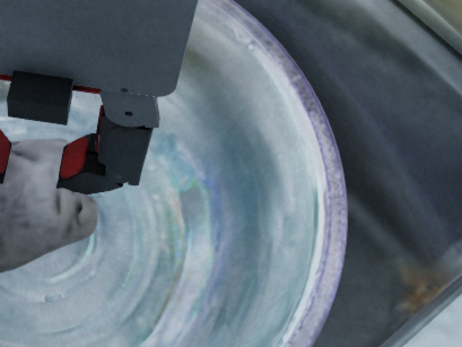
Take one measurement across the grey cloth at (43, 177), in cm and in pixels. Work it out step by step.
Real span ≈ 3.1 cm
Edges: (21, 177), (58, 177)
Apparent span = 58 - 21 = 37 px
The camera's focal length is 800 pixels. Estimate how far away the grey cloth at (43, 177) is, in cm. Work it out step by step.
Distance from the camera = focal length × real span / apparent span = 800 × 3.1 / 37 = 67.0 cm
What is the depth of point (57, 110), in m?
0.524
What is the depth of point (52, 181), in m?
0.676
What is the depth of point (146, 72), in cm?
51.7
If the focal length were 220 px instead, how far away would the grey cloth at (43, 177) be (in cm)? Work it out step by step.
Distance from the camera = focal length × real span / apparent span = 220 × 3.1 / 37 = 18.4 cm
